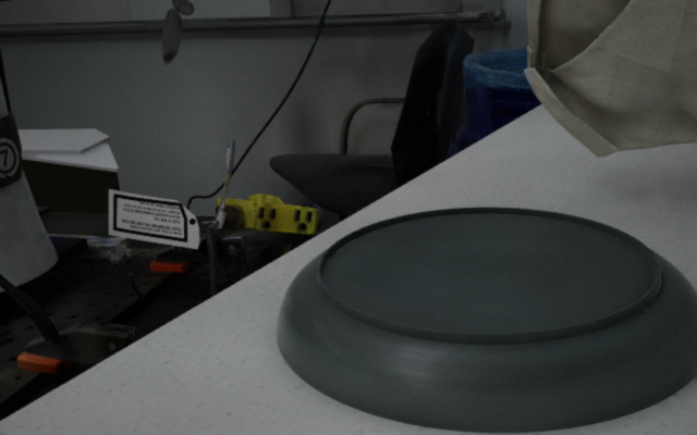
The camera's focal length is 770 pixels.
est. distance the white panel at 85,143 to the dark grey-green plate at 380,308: 1332 millimetres
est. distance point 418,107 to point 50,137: 891 millimetres
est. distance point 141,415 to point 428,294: 161 millimetres
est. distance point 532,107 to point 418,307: 1253 millimetres
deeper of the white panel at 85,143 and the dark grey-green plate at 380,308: The white panel
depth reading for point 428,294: 419 millimetres
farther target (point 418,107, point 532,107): Point 418,107
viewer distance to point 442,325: 383 millimetres
